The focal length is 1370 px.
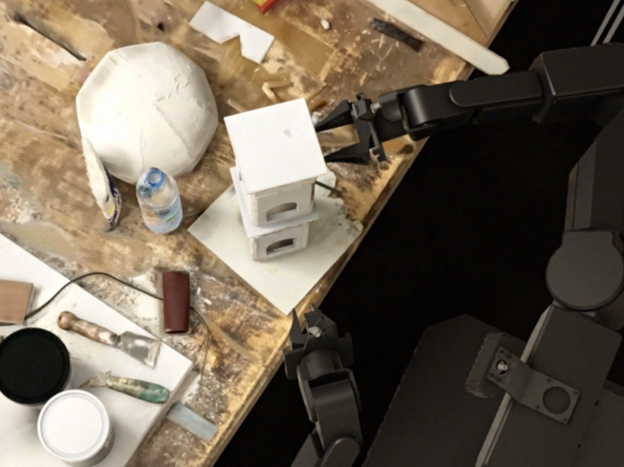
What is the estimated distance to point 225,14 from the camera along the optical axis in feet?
8.270

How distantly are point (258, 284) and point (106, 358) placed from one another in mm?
292

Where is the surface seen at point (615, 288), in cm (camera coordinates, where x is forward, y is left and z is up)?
(199.1, -44.0, -8.0)

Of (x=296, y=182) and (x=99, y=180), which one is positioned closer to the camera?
(x=296, y=182)

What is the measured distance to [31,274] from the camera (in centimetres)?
233.6

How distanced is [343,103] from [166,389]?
563 mm

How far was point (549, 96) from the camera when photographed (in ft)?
7.014

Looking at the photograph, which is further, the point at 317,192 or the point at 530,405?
the point at 317,192

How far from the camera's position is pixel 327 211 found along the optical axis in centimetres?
242.0

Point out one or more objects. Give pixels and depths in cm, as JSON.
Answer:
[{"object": "white sheet", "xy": [331, 230], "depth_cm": 241.1}, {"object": "white dome", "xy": [136, 97], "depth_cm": 233.3}, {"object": "scraper", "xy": [142, 343], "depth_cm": 230.2}]

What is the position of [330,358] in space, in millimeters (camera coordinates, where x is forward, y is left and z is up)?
(1989, -27, -182)

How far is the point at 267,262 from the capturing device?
2.390 metres

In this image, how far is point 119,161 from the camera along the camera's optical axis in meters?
2.360

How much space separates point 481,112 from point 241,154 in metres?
0.400

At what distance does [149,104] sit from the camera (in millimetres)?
2331

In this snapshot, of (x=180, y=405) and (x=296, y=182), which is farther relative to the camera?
(x=180, y=405)

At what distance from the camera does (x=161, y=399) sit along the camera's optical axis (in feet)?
7.428

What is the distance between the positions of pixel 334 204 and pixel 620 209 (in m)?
0.551
